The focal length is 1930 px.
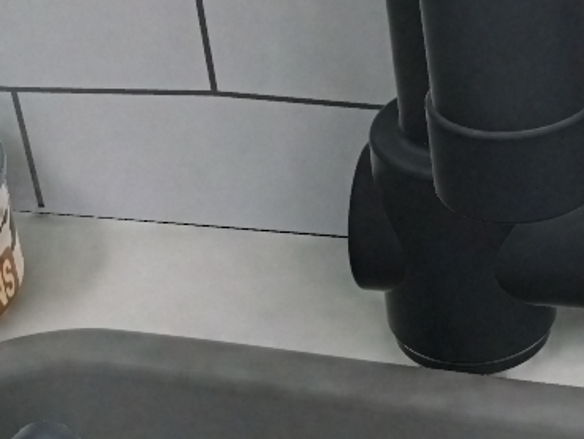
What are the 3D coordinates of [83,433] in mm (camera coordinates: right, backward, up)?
(-45, -419, -46)

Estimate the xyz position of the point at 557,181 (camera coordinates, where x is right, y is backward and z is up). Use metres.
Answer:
(0.037, -0.268, 0.005)

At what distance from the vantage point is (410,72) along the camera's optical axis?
370mm

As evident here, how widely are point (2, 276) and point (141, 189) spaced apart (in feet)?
0.138

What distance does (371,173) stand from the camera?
1.283 feet

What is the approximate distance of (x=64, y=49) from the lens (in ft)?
1.437

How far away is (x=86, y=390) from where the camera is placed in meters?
0.414

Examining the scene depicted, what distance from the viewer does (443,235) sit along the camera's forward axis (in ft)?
1.246

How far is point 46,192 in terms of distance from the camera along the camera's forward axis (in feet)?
1.523

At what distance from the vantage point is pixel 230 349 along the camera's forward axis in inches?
16.05

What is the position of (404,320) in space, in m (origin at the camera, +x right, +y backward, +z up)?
(0.023, -0.400, -0.021)

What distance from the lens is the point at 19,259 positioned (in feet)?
1.457

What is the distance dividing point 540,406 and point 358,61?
0.285ft

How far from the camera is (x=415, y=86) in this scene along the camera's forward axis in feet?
1.216
